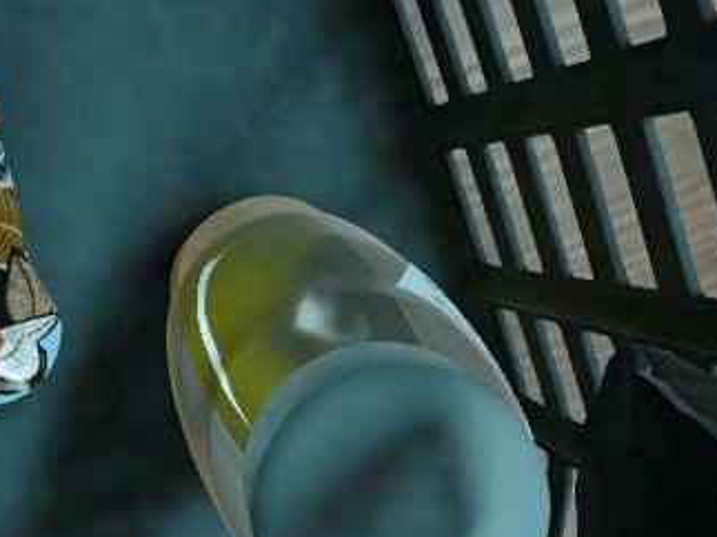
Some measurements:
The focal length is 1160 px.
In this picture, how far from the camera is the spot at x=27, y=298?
The distance between the lens and the spot at x=27, y=298 is 23.9 centimetres.
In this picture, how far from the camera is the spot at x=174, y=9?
The distance between the lens and the spot at x=174, y=9 is 26.4 centimetres.
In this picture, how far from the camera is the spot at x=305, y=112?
The distance between the lens and the spot at x=305, y=112 is 27.0 centimetres.
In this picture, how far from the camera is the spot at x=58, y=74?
The distance between the lens and the spot at x=58, y=74 is 26.1 centimetres.
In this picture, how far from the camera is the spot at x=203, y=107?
The distance between the lens and the spot at x=203, y=107 is 26.7 centimetres.
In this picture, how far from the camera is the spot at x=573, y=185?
The distance between the lens and the spot at x=573, y=185 is 19.6 centimetres.
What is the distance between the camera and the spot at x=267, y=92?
The image puts the spot at x=267, y=92 at a depth of 26.8 centimetres.
